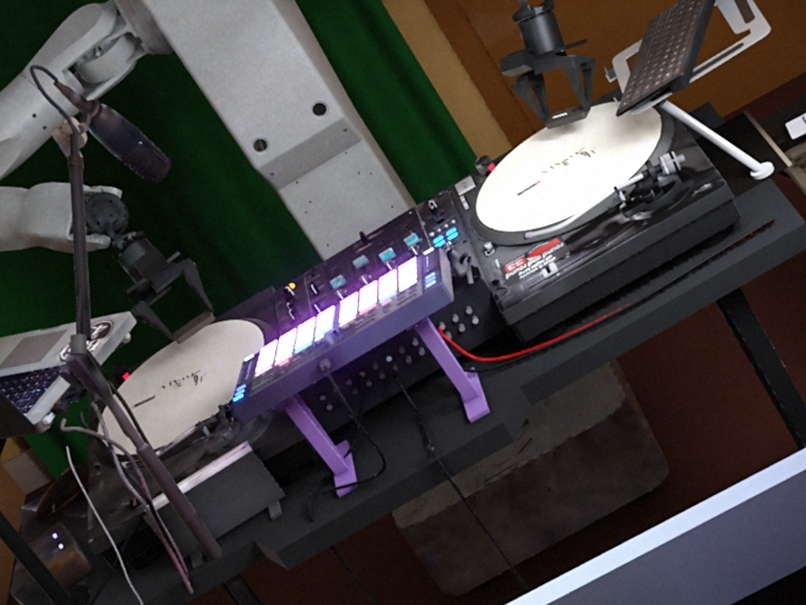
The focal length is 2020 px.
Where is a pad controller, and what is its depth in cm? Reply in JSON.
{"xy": [299, 365], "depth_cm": 267.7}
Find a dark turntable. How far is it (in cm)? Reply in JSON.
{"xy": [678, 205], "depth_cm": 274.4}
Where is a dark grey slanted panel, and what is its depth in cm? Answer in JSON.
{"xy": [246, 486], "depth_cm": 286.0}
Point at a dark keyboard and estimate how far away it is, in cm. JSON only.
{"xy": [675, 51], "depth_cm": 281.9}
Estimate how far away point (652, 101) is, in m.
2.79
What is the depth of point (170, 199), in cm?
502.2
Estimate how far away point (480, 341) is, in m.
2.87
